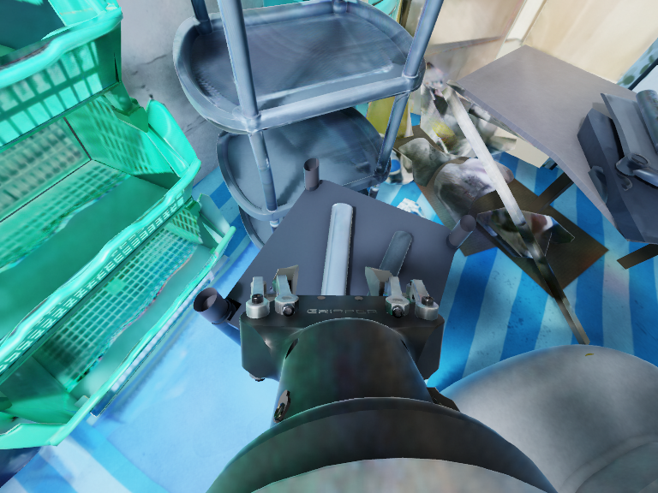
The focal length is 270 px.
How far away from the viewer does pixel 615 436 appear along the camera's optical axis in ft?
1.317

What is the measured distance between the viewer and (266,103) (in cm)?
45.1

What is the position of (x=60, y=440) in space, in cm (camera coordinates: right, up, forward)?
(-47.6, -34.4, 47.9)

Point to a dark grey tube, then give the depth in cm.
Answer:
(389, 261), 37.1 cm

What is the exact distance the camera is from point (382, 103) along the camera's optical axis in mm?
1110

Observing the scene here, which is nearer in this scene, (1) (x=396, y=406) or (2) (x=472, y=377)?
(1) (x=396, y=406)

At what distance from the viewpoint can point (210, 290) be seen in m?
0.328

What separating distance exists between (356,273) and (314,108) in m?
0.274

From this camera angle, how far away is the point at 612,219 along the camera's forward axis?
463mm

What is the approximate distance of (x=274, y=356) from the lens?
0.106 metres

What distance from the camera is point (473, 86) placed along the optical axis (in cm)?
65.4

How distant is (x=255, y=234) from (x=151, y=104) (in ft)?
1.452

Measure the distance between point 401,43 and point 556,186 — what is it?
0.709 m

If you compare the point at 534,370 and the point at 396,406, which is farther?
the point at 534,370

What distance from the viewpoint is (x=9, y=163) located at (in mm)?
525

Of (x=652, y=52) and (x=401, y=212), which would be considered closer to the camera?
(x=401, y=212)

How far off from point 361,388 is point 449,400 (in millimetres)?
26

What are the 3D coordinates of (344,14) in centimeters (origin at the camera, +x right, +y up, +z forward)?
(3.6, 52.3, 60.7)
